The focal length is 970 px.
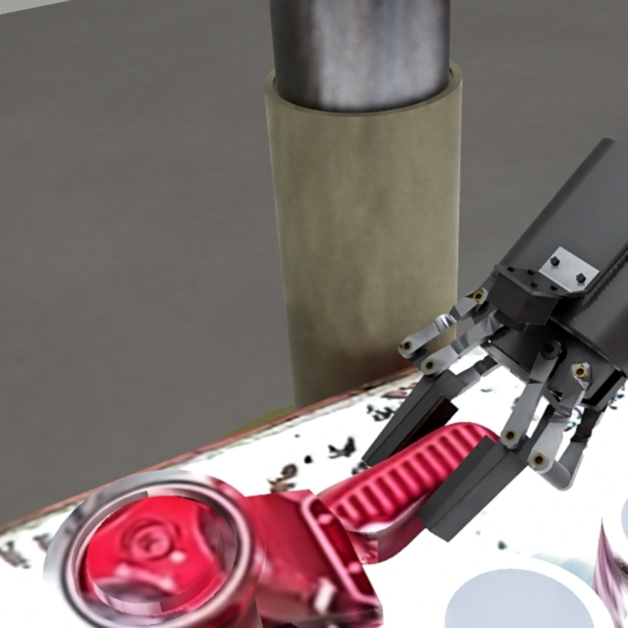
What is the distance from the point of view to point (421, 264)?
2.577 ft

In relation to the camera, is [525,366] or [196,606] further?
[525,366]

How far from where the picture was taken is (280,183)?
2.560ft

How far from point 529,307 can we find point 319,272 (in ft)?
1.146

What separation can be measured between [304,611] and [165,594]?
6.1 centimetres

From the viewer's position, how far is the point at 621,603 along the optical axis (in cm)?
53.9

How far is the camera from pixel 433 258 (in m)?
0.791

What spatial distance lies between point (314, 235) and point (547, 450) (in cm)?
36.0

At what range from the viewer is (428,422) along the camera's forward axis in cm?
51.8

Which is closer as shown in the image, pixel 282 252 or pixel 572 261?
pixel 572 261

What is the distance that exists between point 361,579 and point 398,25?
407mm

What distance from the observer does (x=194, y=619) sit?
1.360 ft

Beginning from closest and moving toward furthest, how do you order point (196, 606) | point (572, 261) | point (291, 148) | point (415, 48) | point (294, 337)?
point (196, 606) → point (572, 261) → point (415, 48) → point (291, 148) → point (294, 337)

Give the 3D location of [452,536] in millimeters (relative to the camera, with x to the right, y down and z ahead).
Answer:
(70, 112, 490)

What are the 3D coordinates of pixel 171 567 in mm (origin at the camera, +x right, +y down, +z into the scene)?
(-63, 113, 431)

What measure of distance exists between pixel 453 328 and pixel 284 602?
479 mm

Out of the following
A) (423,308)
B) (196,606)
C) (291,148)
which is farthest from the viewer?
(423,308)

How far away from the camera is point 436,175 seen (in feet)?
2.463

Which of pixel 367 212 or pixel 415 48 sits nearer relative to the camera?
pixel 415 48

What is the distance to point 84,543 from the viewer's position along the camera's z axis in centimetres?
45.5

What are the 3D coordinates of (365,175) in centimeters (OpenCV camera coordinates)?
(3.9, -10.4, 72.8)

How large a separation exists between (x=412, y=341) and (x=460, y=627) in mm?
163

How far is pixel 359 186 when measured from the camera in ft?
2.408
